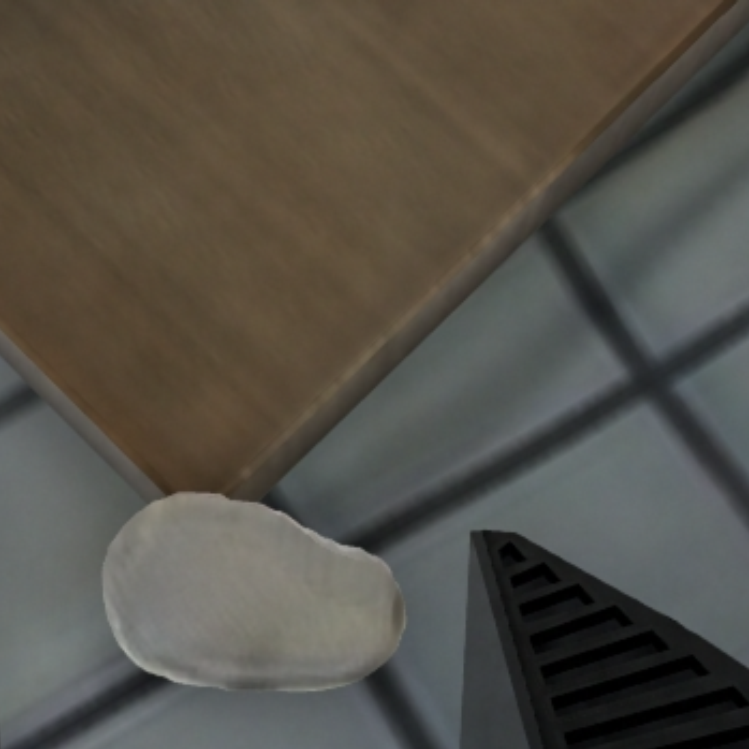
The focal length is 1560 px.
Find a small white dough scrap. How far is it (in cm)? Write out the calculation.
Position in the image: (258, 604)
Endpoints: (103, 592), (401, 592)
Size in pixels = 401 − 103 = 298 px
Physical size ≈ 3.3 cm
Depth = focal length × physical size ÷ size in pixels = 1560 × 3.3 ÷ 298 = 17.3 cm
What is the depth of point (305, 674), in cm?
17.5
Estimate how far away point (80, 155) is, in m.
0.181
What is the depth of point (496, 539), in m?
0.148
